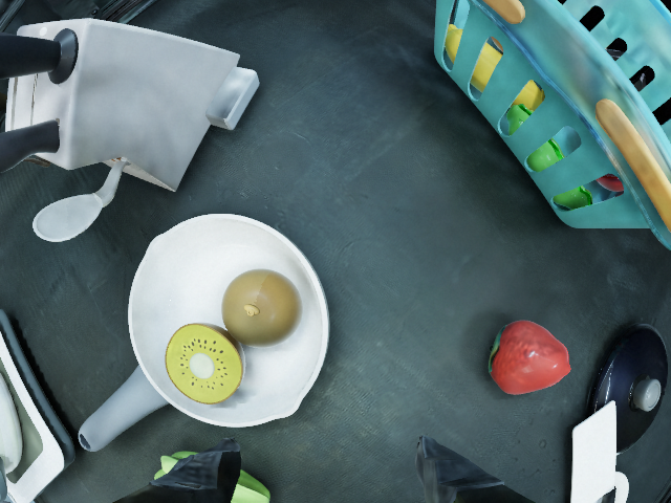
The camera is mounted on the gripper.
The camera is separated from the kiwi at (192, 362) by 16 cm.
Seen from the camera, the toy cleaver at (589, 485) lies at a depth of 16 cm.
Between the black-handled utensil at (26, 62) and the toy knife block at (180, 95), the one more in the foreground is the black-handled utensil.
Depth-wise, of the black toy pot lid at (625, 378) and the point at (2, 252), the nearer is the black toy pot lid at (625, 378).
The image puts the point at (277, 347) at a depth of 19 cm.
